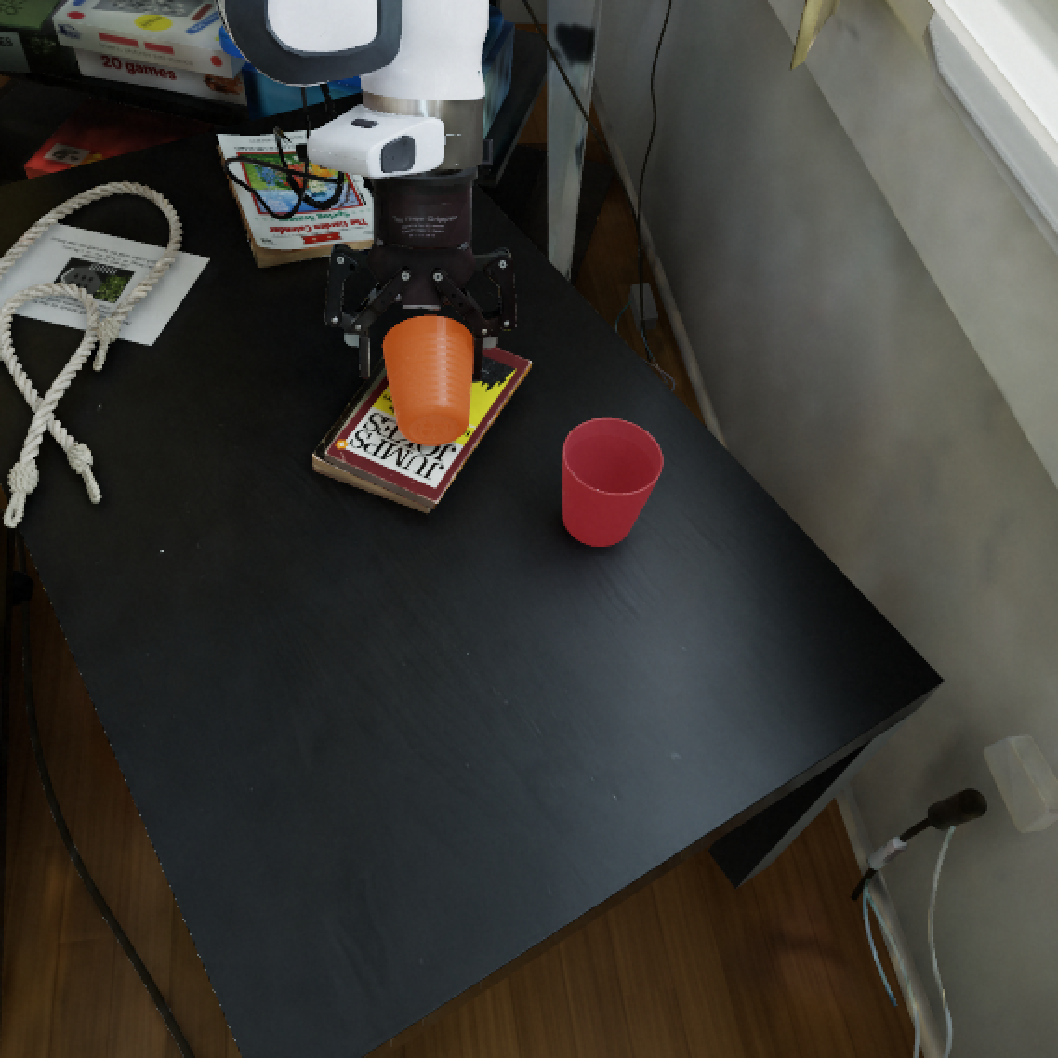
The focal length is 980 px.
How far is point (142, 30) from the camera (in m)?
1.327
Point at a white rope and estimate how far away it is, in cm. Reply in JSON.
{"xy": [41, 421], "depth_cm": 80.2}
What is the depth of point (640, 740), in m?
0.698
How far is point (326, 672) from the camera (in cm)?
71.3
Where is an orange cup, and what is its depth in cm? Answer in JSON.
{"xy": [417, 367], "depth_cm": 77.1}
